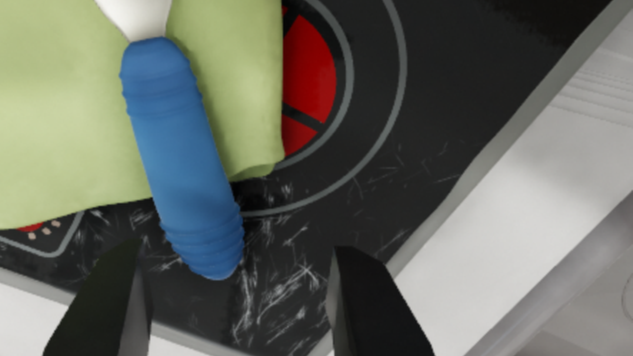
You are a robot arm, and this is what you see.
Q: I need to know whether point x=153, y=288 is less than 200 mm from the hand's fingertips.
A: Yes
